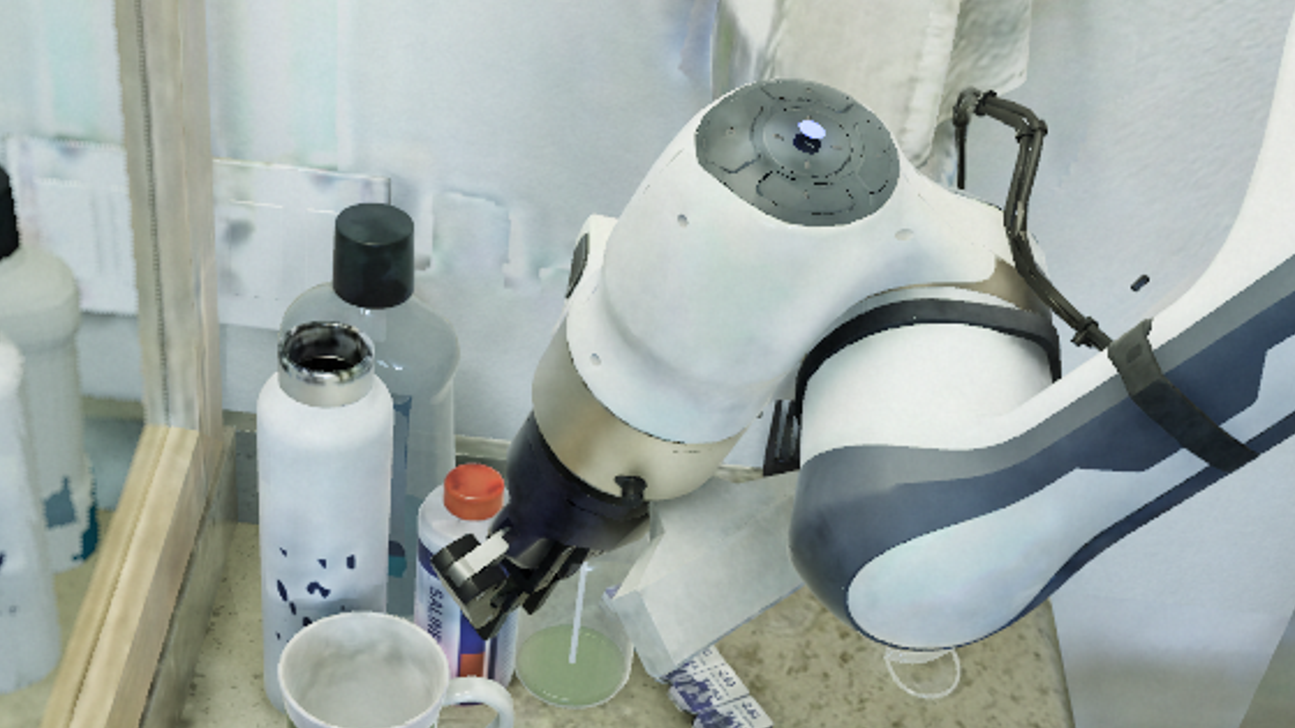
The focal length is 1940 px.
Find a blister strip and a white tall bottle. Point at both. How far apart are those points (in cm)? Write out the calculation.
Blister strip: pixel (704, 689), depth ≈ 119.5 cm
White tall bottle: pixel (338, 444), depth ≈ 100.7 cm
Gap in the image plane ≈ 23.8 cm
Depth gap = 119.5 - 100.7 = 18.8 cm
Distance = √(gap in the image plane² + depth gap²) = √(23.8² + 18.8²) = 30.3 cm
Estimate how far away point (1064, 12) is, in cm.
104.2
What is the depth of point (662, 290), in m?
0.70
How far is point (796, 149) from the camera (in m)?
0.67
